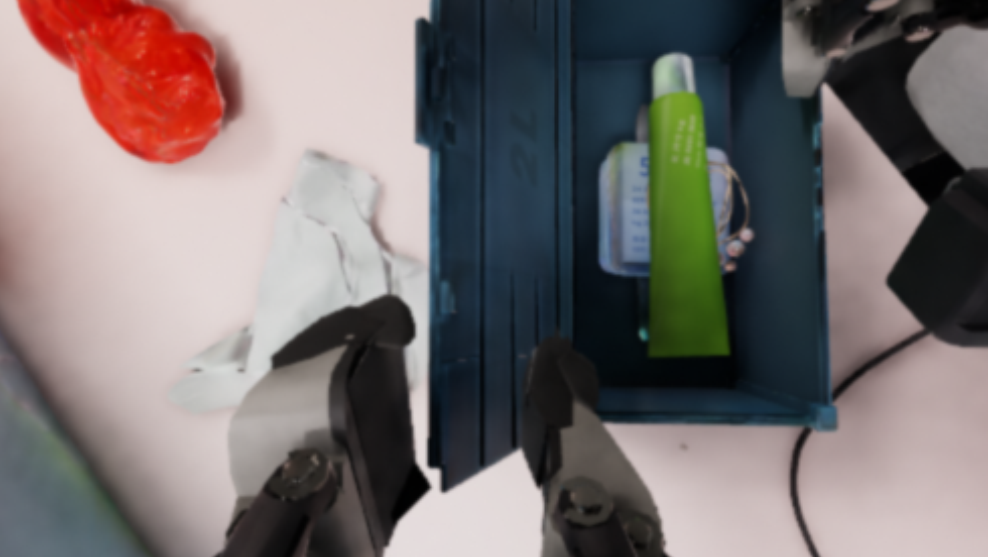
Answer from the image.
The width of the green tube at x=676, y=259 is 3.4 cm.
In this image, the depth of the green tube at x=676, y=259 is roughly 24.1 cm.
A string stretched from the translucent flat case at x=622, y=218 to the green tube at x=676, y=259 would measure 3.5 cm.
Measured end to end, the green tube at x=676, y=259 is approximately 13.4 cm.
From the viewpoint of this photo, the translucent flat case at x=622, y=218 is 25.1 cm away.
